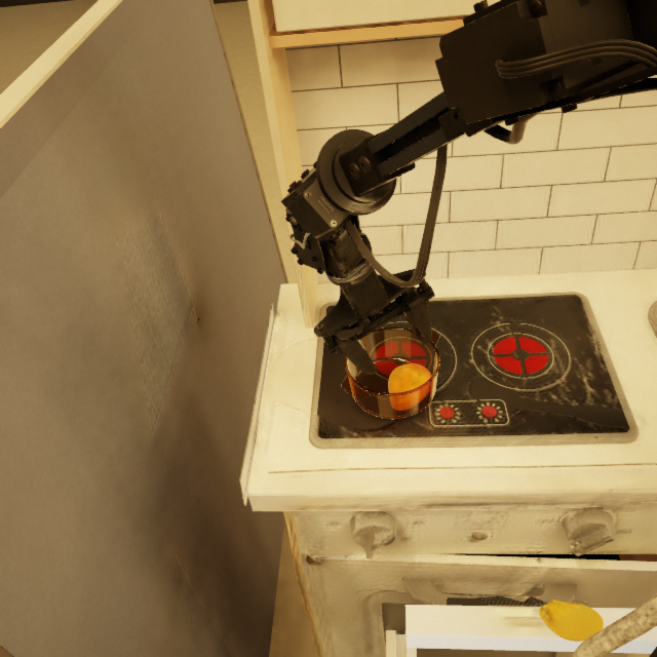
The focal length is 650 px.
In the real scene, the knob @ 371,524 and the surface at 457,431 are separated by 11cm, point to point.
From the lens, the knob @ 371,524 is about 55cm away.
Measured in 3D, the distance from the surface at 74,647 to the surface at 259,14 is 53cm.
The surface at 74,647 has a depth from the camera of 54cm.
Measured in 3D, the distance from the surface at 485,331 to the surface at 438,262 is 10cm.
Along the camera's viewing axis, the surface at 355,460 is 55cm out.
